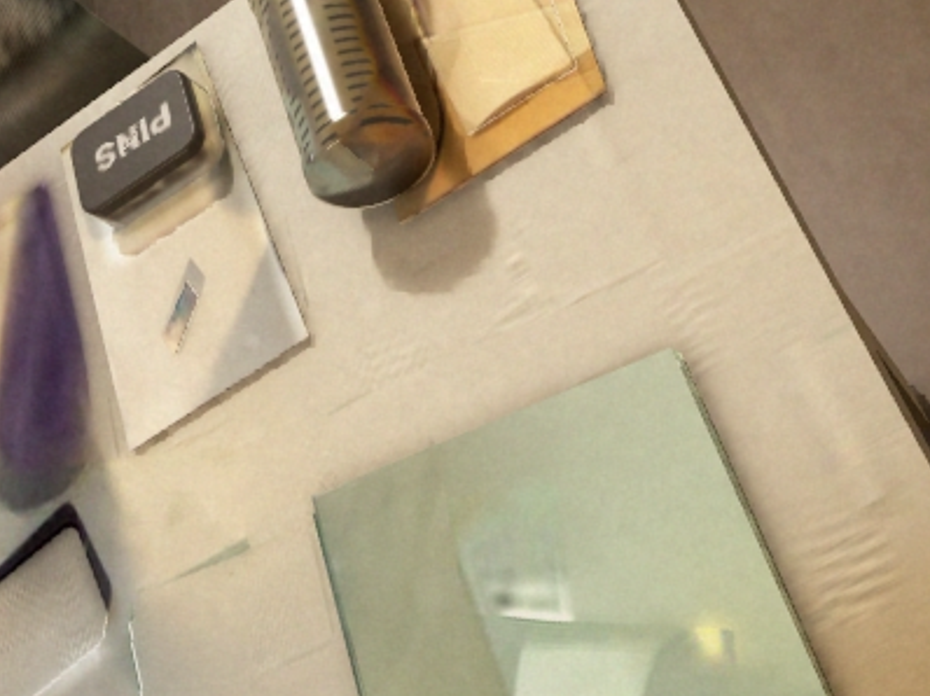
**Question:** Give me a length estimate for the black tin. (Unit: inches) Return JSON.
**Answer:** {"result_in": 4.1}

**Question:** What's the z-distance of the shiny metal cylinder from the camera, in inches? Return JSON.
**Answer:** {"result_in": 31.1}

